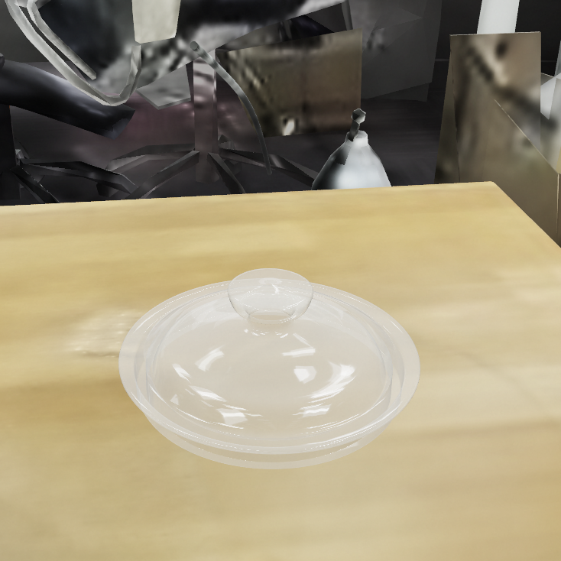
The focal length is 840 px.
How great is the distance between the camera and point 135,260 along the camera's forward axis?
33.8 centimetres

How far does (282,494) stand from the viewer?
0.741 feet

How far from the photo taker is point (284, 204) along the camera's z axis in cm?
38.9

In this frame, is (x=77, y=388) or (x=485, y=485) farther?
(x=77, y=388)

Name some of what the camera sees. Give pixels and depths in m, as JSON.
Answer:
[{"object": "clear round lid", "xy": [262, 400], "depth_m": 0.234}]

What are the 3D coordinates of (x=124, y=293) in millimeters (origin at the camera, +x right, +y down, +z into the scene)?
(-59, 5, 315)

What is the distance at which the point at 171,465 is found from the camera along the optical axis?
234 millimetres

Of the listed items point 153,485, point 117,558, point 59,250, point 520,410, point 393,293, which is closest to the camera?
point 117,558

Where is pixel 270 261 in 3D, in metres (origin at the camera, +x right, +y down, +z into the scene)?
(-0.004, -0.008, 0.341)

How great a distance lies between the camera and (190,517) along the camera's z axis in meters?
0.218

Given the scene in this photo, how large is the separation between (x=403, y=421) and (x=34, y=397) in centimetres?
11.4

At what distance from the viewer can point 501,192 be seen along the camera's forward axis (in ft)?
1.334

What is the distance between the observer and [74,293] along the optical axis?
31.4 cm

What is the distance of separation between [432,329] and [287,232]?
9.0 centimetres

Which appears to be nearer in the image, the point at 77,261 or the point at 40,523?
the point at 40,523

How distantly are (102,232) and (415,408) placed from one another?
0.166m

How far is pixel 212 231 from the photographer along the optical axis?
0.362 m

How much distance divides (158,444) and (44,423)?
3.6cm
